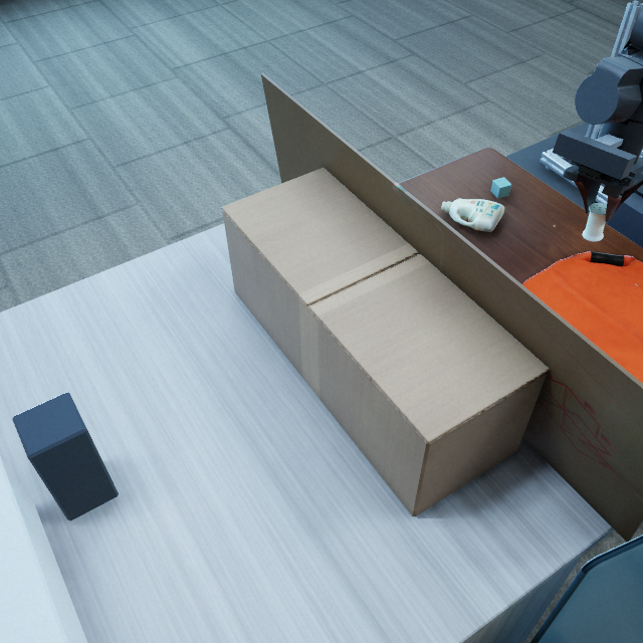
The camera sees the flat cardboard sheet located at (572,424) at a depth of 81.1 cm.
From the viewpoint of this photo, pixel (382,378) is 78.5 cm away.
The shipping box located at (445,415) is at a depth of 74.9 cm.
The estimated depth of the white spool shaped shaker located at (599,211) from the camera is 94.8 cm.
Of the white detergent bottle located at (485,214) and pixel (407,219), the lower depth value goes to pixel (407,219).
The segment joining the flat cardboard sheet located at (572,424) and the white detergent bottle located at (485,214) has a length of 38.4 cm.
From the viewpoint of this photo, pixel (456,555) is 82.9 cm away.
